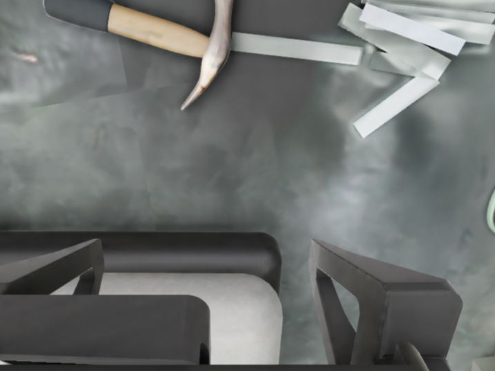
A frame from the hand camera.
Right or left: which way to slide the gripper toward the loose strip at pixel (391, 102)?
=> Right
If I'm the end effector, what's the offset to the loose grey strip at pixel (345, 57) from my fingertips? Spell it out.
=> Fourteen centimetres right, then four centimetres up, then thirty-three centimetres forward
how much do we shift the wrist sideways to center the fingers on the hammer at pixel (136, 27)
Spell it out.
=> Eight centimetres left
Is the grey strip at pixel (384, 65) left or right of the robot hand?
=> Right
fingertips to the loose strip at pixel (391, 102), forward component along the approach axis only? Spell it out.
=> Thirty-three centimetres
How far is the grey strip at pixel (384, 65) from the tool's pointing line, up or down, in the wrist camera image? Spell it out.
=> Three centimetres up
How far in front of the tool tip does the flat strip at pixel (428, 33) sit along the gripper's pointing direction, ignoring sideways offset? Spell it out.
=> Thirty centimetres
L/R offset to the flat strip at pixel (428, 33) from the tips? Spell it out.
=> Twenty-one centimetres right
